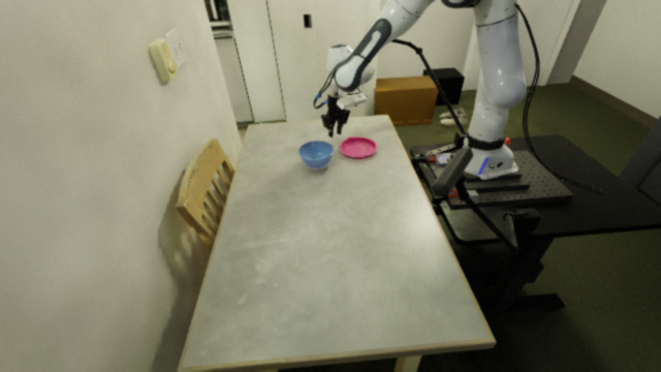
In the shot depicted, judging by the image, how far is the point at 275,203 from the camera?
114.3 centimetres

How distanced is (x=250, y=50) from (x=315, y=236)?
2.20 m

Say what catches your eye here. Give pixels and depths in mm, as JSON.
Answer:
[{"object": "blue bowl", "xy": [310, 156], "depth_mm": 1345}, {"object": "pink plate", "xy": [369, 146], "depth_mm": 1416}, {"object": "wooden chair", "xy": [194, 186], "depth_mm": 1059}]

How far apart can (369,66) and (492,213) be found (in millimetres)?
680

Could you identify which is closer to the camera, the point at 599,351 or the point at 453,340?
the point at 453,340

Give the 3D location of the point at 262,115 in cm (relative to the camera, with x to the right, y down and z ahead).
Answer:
(-67.0, -70.1, 302.2)

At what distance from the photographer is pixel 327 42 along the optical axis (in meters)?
2.63

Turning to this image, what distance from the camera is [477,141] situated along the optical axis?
1.08 m

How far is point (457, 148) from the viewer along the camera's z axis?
1.40 metres

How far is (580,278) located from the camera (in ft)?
5.53

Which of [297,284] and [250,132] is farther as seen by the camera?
[250,132]

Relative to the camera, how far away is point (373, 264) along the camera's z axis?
91.4 cm

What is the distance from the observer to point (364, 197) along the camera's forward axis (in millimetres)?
1145

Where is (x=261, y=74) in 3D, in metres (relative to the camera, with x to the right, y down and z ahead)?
(-0.624, -1.009, 2.774)

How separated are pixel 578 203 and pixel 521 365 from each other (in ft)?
2.57

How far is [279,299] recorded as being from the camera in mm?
838

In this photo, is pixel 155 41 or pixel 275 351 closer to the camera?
pixel 275 351

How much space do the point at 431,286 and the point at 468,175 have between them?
497 millimetres
